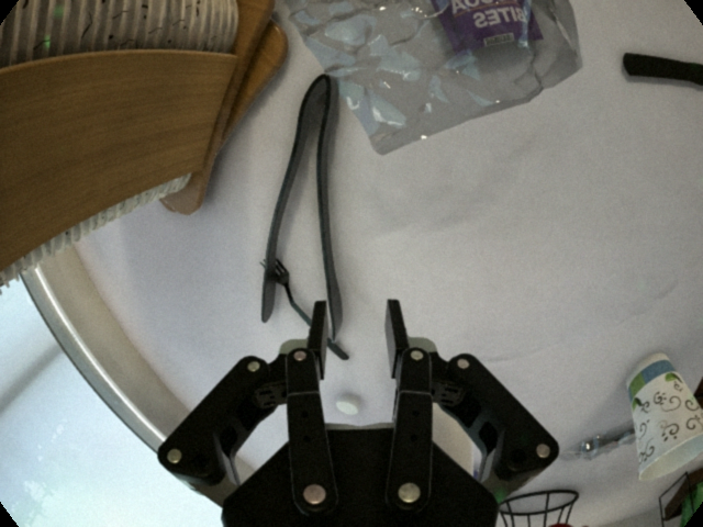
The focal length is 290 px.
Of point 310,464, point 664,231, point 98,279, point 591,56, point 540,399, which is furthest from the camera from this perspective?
point 98,279

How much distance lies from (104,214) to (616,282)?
38.8cm

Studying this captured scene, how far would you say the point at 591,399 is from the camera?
22.3 centimetres

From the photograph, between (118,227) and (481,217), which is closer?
(481,217)

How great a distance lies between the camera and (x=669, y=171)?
0.112 meters

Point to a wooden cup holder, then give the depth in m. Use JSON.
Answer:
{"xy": [138, 109], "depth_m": 0.115}

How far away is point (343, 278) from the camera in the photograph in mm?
249

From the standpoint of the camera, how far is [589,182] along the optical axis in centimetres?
14.6

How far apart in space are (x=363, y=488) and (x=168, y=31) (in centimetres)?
22.2

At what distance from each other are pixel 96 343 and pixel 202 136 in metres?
0.626

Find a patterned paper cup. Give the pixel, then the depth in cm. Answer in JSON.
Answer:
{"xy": [650, 382], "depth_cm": 15.5}

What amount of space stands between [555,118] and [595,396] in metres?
0.291

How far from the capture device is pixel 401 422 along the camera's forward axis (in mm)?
81

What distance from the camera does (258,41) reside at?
15.6 cm

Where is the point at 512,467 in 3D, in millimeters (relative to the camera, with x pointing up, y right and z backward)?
(-63, 49, -65)

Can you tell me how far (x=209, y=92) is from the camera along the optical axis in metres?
0.158

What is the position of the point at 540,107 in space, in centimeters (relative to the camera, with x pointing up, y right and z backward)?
(9.7, 11.8, -13.7)

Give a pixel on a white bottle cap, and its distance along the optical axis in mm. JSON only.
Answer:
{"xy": [349, 404], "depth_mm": 321}

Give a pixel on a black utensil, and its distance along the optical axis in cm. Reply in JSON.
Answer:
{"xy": [281, 278], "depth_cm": 26.9}

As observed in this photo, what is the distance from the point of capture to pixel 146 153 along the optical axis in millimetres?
143

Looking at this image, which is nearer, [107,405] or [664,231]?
[664,231]
